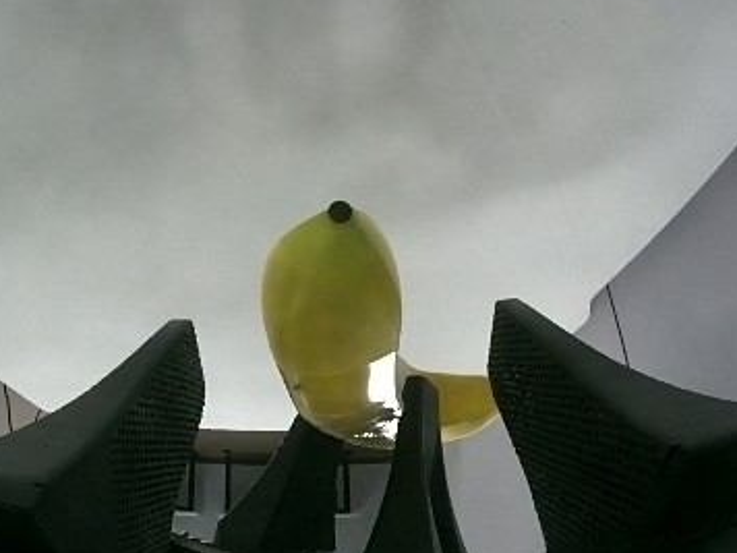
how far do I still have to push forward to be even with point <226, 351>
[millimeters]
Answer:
Approx. 253 millimeters.
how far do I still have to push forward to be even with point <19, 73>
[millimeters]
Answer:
Approx. 83 millimeters.
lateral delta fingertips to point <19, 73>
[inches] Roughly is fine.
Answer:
5 inches to the left, approximately.
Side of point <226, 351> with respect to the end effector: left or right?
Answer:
Confirmed: left.
